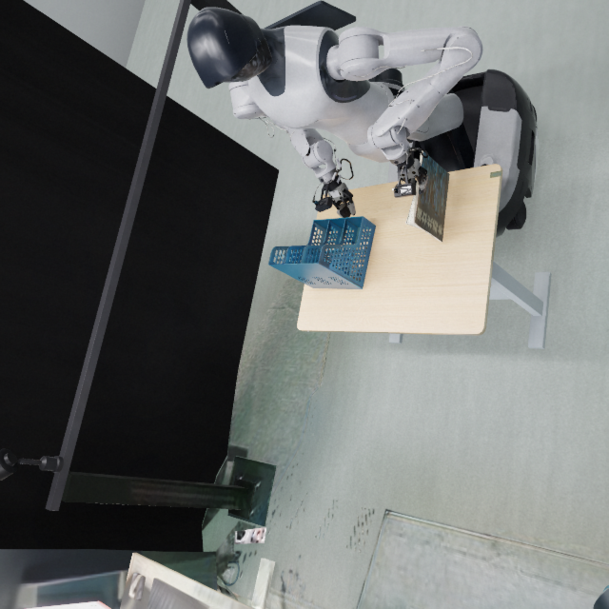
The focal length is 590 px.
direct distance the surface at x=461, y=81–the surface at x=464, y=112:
0.5 ft.
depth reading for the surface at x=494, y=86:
8.1 ft.
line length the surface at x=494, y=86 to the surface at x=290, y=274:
3.9 ft.
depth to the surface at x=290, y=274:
7.5 ft.
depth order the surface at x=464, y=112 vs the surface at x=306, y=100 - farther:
The surface at x=464, y=112.
